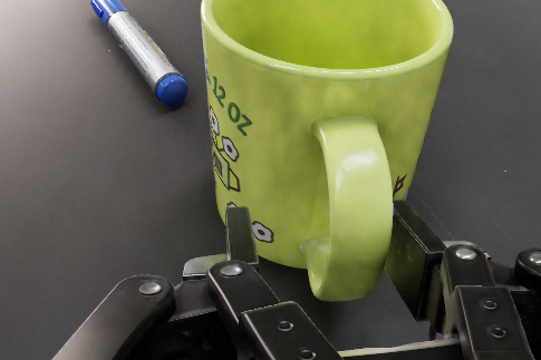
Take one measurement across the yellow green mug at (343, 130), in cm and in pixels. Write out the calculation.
True size ≈ 7.7 cm
Endpoints: (207, 93), (421, 151)
Apparent size = sqrt((421 - 207)^2 + (151 - 93)^2) = 222 px
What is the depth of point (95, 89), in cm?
31.1
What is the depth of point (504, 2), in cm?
37.3
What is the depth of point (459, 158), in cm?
25.6
